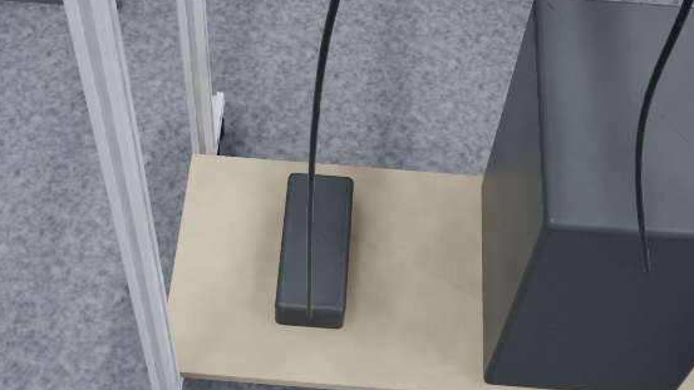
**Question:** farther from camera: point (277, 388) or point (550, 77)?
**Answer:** point (277, 388)

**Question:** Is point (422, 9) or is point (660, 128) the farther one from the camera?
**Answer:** point (422, 9)

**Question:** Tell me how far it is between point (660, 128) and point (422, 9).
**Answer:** about 56.1 centimeters

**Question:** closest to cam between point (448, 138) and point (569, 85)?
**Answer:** point (569, 85)

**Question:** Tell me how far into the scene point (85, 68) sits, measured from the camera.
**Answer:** about 57.0 centimeters

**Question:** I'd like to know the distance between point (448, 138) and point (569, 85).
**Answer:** about 40.7 centimeters

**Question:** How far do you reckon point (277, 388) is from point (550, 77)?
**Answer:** about 40.8 centimeters

